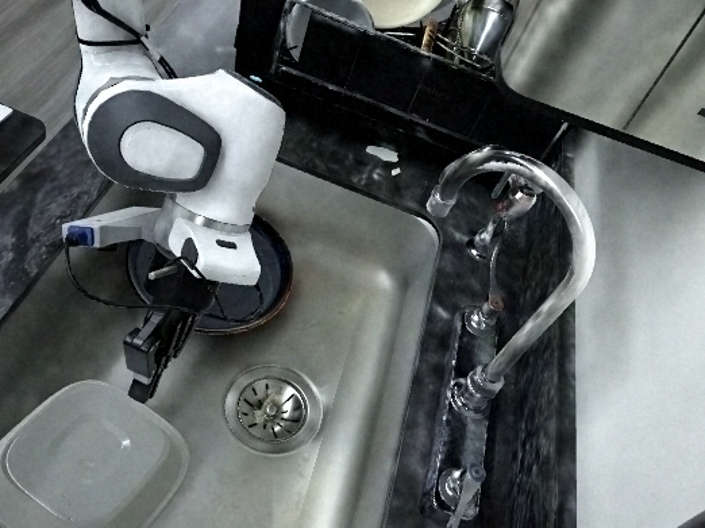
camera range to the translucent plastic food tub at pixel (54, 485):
0.620 metres
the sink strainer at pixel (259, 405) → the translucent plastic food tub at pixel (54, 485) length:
0.261 metres
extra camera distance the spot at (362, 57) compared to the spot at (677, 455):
0.382 metres
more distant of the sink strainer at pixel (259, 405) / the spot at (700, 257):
the sink strainer at pixel (259, 405)
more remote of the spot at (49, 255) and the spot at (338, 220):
the spot at (338, 220)
